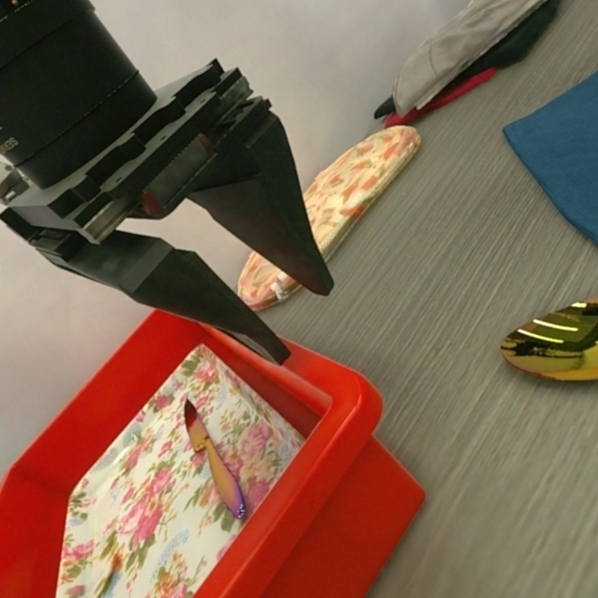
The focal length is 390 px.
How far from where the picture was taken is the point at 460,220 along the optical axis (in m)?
0.317

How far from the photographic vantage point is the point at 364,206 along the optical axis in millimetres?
456

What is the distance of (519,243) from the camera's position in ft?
0.835

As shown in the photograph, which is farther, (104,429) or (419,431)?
(104,429)

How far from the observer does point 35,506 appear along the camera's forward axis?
1.382ft

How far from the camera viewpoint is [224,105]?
13.9cm

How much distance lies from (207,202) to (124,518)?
31.0 cm

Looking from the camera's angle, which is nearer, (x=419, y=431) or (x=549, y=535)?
(x=549, y=535)

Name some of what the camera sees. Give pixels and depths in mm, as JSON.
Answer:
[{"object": "light grey cloth", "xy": [442, 84], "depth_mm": 510}, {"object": "peach patterned pouch", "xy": [379, 162], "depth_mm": 468}, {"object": "iridescent knife", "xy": [200, 440], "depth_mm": 342}, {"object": "iridescent spoon", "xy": [571, 329], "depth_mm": 186}]

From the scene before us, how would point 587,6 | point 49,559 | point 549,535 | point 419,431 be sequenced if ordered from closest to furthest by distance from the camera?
point 549,535 → point 419,431 → point 49,559 → point 587,6

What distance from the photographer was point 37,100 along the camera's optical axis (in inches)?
4.59

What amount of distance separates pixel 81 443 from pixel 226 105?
0.485m

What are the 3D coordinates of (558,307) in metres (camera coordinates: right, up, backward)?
(0.133, -0.004, -0.204)

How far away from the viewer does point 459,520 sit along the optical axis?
0.167 metres

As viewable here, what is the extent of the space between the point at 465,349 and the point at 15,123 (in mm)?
227

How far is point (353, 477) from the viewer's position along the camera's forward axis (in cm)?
15.7

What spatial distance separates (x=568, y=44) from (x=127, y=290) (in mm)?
497

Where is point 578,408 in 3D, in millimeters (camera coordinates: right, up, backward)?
(116, -46, -165)
